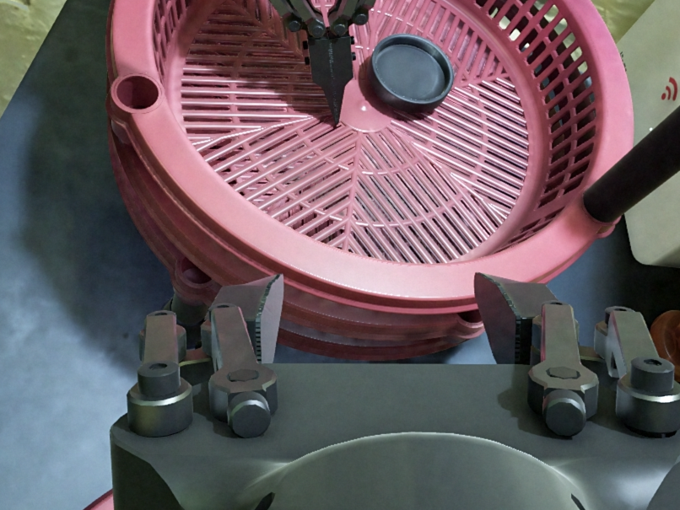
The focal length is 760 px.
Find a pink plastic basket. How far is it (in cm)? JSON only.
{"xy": [262, 241], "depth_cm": 35.7}
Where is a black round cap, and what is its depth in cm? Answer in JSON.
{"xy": [420, 68], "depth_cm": 49.9}
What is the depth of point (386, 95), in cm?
47.6
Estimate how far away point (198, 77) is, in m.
0.465
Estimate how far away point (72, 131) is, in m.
0.549
